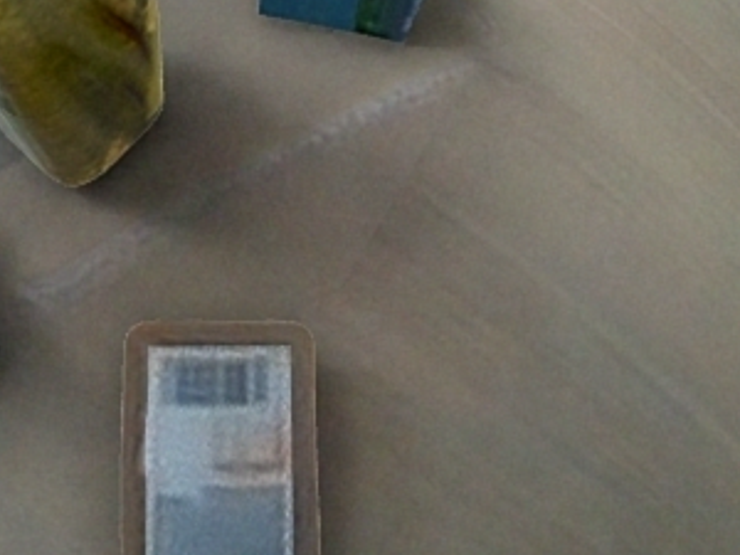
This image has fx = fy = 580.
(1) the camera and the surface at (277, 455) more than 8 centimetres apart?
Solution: yes
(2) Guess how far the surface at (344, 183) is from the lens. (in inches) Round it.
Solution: 9 inches
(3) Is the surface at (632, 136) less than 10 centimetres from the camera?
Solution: no
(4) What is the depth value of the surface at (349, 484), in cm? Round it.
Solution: 20 centimetres
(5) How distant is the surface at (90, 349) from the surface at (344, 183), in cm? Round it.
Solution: 12 centimetres
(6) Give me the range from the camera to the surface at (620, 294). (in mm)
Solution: 257 millimetres
